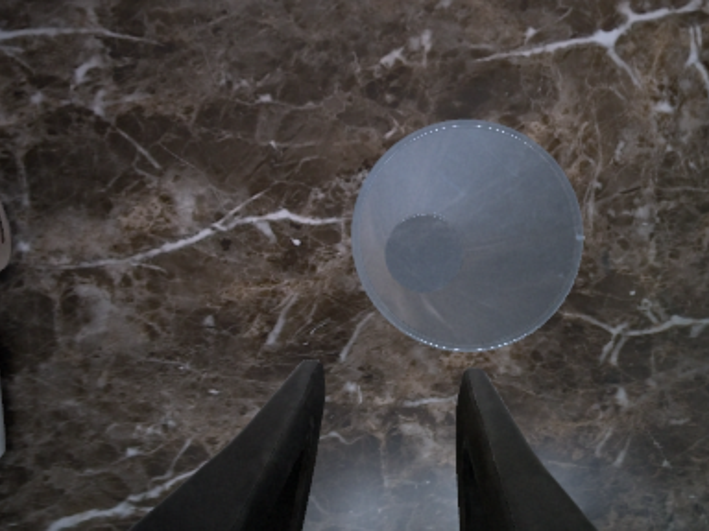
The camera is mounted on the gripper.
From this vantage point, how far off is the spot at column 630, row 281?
26 cm
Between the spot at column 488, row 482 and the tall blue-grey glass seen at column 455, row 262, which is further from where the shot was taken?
the tall blue-grey glass seen at column 455, row 262
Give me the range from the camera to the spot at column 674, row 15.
26 cm
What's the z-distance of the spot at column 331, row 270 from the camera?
27 cm
